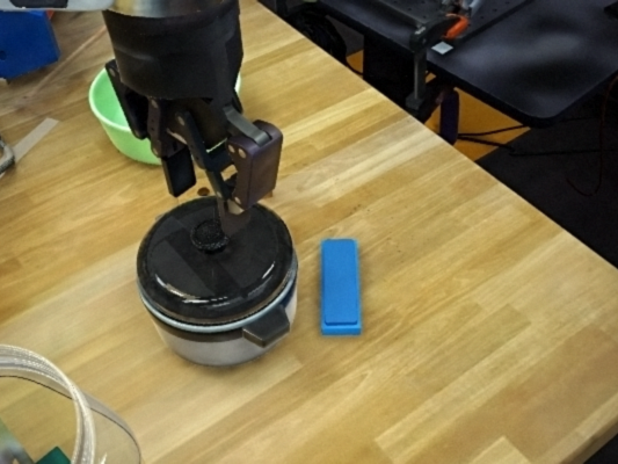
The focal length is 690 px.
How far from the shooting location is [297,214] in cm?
65.9

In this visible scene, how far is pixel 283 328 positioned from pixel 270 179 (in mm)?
121

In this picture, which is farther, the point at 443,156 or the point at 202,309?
the point at 443,156

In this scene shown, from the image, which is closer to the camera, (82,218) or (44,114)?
(82,218)

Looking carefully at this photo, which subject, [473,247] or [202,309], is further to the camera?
[473,247]

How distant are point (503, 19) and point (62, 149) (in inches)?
22.02

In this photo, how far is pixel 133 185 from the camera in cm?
69.6

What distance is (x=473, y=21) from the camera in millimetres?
859

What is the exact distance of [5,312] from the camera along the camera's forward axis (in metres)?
0.593

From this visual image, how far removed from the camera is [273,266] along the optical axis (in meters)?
0.517

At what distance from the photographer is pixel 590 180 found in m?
1.763

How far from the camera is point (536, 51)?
827 millimetres

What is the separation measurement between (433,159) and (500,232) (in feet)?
0.376

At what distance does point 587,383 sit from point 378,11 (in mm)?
565

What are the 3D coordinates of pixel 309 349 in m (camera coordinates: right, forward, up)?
(0.000, 0.555, -0.094)

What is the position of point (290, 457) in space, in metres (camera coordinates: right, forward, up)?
(-0.013, 0.494, -0.161)

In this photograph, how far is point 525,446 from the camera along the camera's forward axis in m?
0.491
